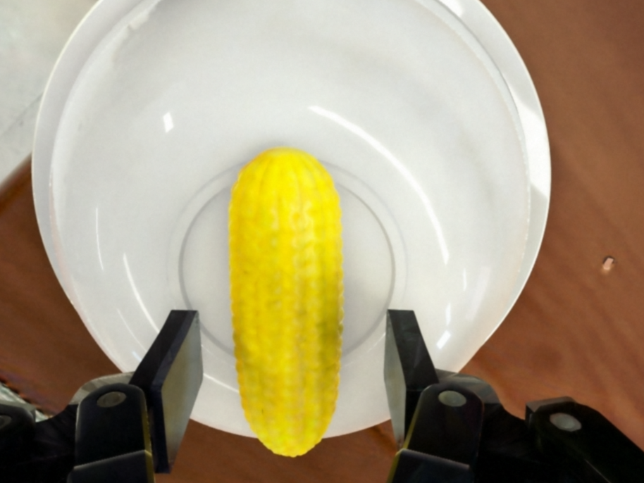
Which sits further from the lens, pixel x=2, y=408 or the yellow corn cob located at x=268, y=190? Tell me briefly.
=> I'd go with the yellow corn cob located at x=268, y=190.
Less than 230 mm between the lens and pixel x=487, y=402? Return a boolean.
=> true
Estimate how far from the lens pixel x=420, y=129 is. Tell me briefly.
=> Roughly 160 mm from the viewpoint.
